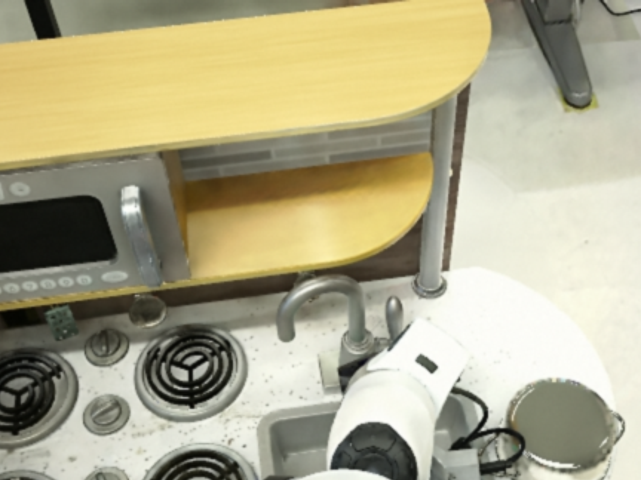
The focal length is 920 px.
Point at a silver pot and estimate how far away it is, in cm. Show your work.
Pixel: (554, 451)
Edges: (504, 414), (609, 463)
Apparent size = sqrt((609 - 504)^2 + (463 - 414)^2) = 116 px
True size: about 12.1 cm
Depth = focal length * true size / apparent size = 920 * 12.1 / 116 = 96.0 cm
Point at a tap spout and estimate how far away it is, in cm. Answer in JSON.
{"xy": [297, 294], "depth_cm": 93.8}
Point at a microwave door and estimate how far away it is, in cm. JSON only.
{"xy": [63, 212], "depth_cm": 79.5}
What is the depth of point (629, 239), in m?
1.96
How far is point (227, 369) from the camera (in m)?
1.09
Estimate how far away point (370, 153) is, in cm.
96.8
